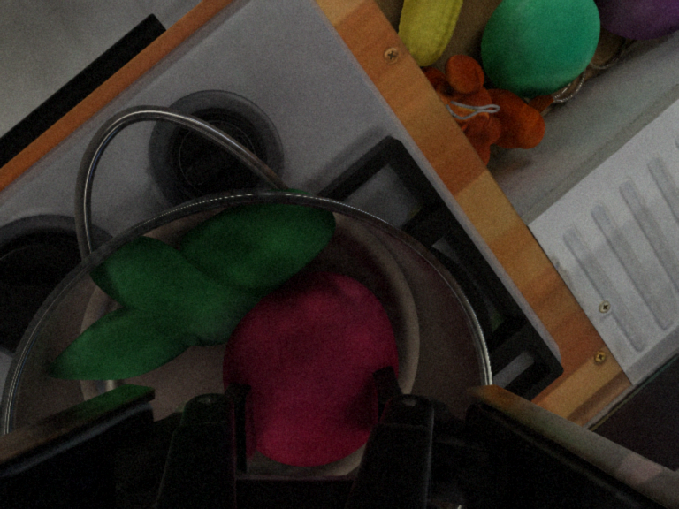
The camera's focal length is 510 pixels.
| distance between the point at (439, 485) and the magenta toy at (270, 336) | 5.7 centimeters |
| the magenta toy at (270, 336) depth from viewpoint | 14.1 centimeters |
| camera-to-point at (96, 352) distance | 13.8 centimeters |
| farther from lens, the point at (201, 444) or the point at (41, 366) | The point at (41, 366) |
| distance to the point at (20, 280) minus distance to the point at (439, 485) | 5.6 centimeters |
| line length the point at (41, 366) to the point at (404, 208) | 14.2 centimeters |
| 3D dist the point at (96, 352) to the point at (409, 105) | 15.7 centimeters |
| the point at (404, 208) range from camera | 21.5 centimeters |
